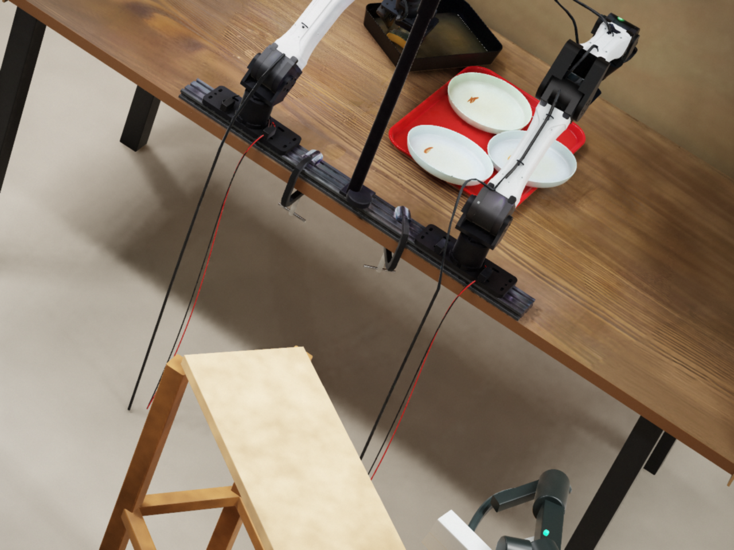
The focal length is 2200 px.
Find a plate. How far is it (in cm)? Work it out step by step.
Location: (448, 144)
Opposite edges: (407, 135), (490, 176)
Apparent size = sqrt((490 - 407)^2 + (176 - 135)^2) = 93 px
Real size: about 18.2 cm
Depth = focal length * real size / apparent size = 2200 * 18.2 / 93 = 430.5 cm
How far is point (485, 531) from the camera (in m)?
4.724
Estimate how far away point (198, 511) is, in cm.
450.5
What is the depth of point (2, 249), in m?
4.896
